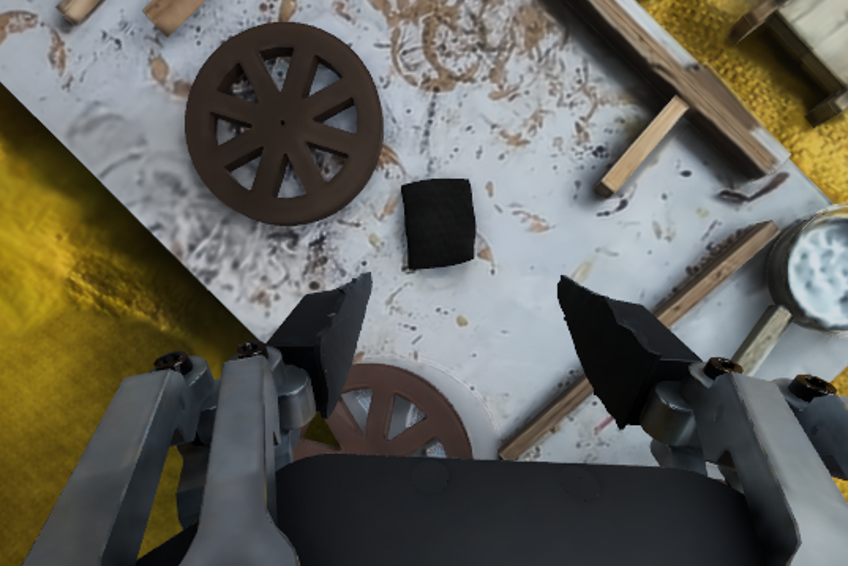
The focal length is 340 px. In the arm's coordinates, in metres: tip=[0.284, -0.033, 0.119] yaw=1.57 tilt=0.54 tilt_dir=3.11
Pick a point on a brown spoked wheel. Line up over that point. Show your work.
Brown spoked wheel: at (283, 136)
Going straight down, the gripper lands at: (449, 299)
Gap right in the picture ~ -0.113 m
Gap up in the picture ~ 0.101 m
Picture right, in the arm's axes = (cos(yaw), sin(yaw)) = (cos(1.57), sin(1.57)) = (0.001, 1.000)
Picture up, in the arm's axes = (-sin(yaw), cos(yaw)) = (-1.000, 0.001)
Move = gap right * picture right + gap up * picture up = -0.113 * (0.001, 1.000) + 0.101 * (-1.000, 0.001) = (-0.101, -0.113) m
Target = tip + move = (0.284, -0.033) + (-0.101, -0.113) = (0.183, -0.146) m
Distance to move = sqrt((-0.101)**2 + (-0.113)**2) = 0.152 m
Lined up before moving (within 0.02 m)? 0.152 >= 0.02, so no
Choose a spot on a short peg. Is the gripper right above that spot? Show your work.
Short peg: at (627, 158)
Going straight down, the gripper lands at: (449, 299)
Gap right in the picture ~ 0.107 m
Gap up in the picture ~ 0.092 m
Picture right, in the arm's axes = (cos(yaw), sin(yaw)) = (cos(1.57), sin(1.57)) = (0.001, 1.000)
Picture up, in the arm's axes = (-sin(yaw), cos(yaw)) = (-1.000, 0.001)
Move = gap right * picture right + gap up * picture up = 0.107 * (0.001, 1.000) + 0.092 * (-1.000, 0.001) = (-0.092, 0.107) m
Target = tip + move = (0.284, -0.033) + (-0.092, 0.107) = (0.192, 0.074) m
Distance to move = sqrt((-0.092)**2 + 0.107**2) = 0.141 m
Lined up (within 0.02 m)? 0.141 >= 0.02, so no
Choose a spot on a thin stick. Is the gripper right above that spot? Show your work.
Thin stick: at (744, 250)
Going straight down, the gripper lands at: (449, 299)
Gap right in the picture ~ 0.182 m
Gap up in the picture ~ 0.037 m
Picture right, in the arm's axes = (cos(yaw), sin(yaw)) = (cos(1.57), sin(1.57)) = (0.001, 1.000)
Picture up, in the arm's axes = (-sin(yaw), cos(yaw)) = (-1.000, 0.001)
Move = gap right * picture right + gap up * picture up = 0.182 * (0.001, 1.000) + 0.037 * (-1.000, 0.001) = (-0.037, 0.182) m
Target = tip + move = (0.284, -0.033) + (-0.037, 0.182) = (0.247, 0.149) m
Distance to move = sqrt((-0.037)**2 + 0.182**2) = 0.186 m
Lined up (within 0.02 m)? 0.186 >= 0.02, so no
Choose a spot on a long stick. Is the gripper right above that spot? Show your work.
Long stick: at (630, 41)
Going straight down, the gripper lands at: (449, 299)
Gap right in the picture ~ 0.107 m
Gap up in the picture ~ 0.166 m
Picture right, in the arm's axes = (cos(yaw), sin(yaw)) = (cos(1.57), sin(1.57)) = (0.001, 1.000)
Picture up, in the arm's axes = (-sin(yaw), cos(yaw)) = (-1.000, 0.001)
Move = gap right * picture right + gap up * picture up = 0.107 * (0.001, 1.000) + 0.166 * (-1.000, 0.001) = (-0.166, 0.107) m
Target = tip + move = (0.284, -0.033) + (-0.166, 0.107) = (0.118, 0.074) m
Distance to move = sqrt((-0.166)**2 + 0.107**2) = 0.197 m
Lined up (within 0.02 m)? 0.197 >= 0.02, so no
